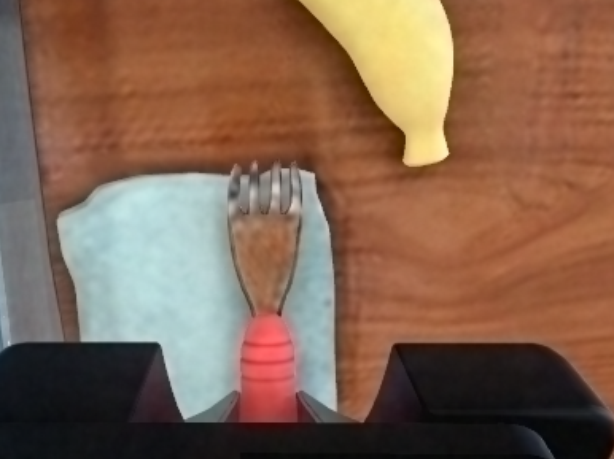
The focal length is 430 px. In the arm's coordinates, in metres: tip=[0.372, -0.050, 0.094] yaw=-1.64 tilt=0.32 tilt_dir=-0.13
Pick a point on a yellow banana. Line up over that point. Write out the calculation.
Yellow banana: pixel (382, 19)
Where the gripper would land: (263, 369)
Gap right in the picture ≈ 0.040 m
Gap up in the picture ≈ 0.131 m
Picture right, in the arm's axes = (cos(yaw), sin(yaw)) = (cos(-1.64), sin(-1.64)) = (-0.069, -0.998)
Picture up, in the arm's axes = (-sin(yaw), cos(yaw)) = (0.998, -0.069)
Move = gap right × picture right + gap up × picture up = 0.040 × (-0.069, -0.998) + 0.131 × (0.998, -0.069) = (0.128, -0.049) m
Target = tip + move = (0.372, -0.050) + (0.128, -0.049) = (0.500, -0.099) m
Distance to move = √(0.128² + (-0.049)²) = 0.137 m
Lined up before the move (within 0.02 m)? 0.137 ≥ 0.02, so no
